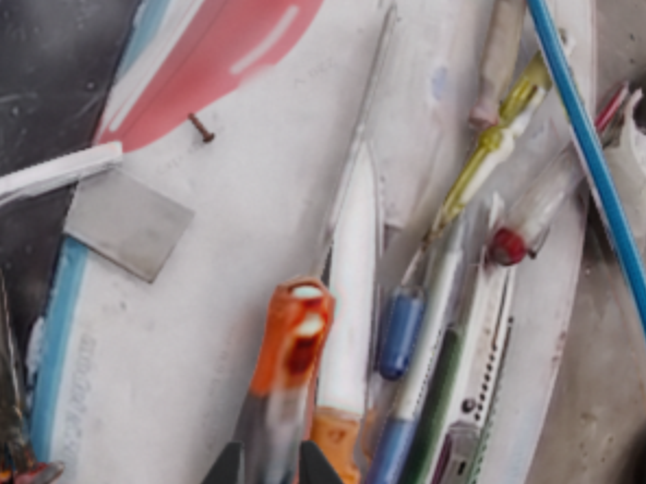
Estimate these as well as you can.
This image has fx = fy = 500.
Between the spot at pixel (561, 16) and the spot at pixel (269, 284), what's closest to the camera?
the spot at pixel (269, 284)

How far does the camera sit from the blue pen at (393, 450)?
17.1 cm

Estimate the distance between the camera and the spot at pixel (214, 101).
17.4 cm

Quick sanity check: the spot at pixel (479, 397) more than 8 cm out from the camera?
yes

how far away is the spot at pixel (110, 77) from the camera in this shot
16.5 cm

Distance from the blue pen at (393, 450) to the spot at pixel (561, 16)?
21.4 cm

